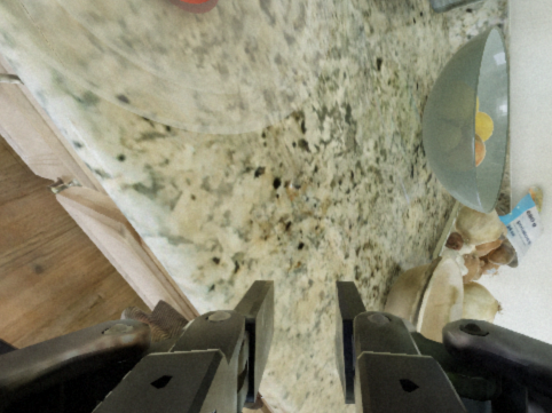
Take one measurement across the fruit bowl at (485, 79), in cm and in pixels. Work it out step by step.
Physical size ≈ 23.5 cm
Opposite edges: (466, 42), (466, 205)
Size in pixels = 205 - 42 = 163 px
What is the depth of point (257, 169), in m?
0.232
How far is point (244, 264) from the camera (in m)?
0.229
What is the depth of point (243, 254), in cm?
22.7
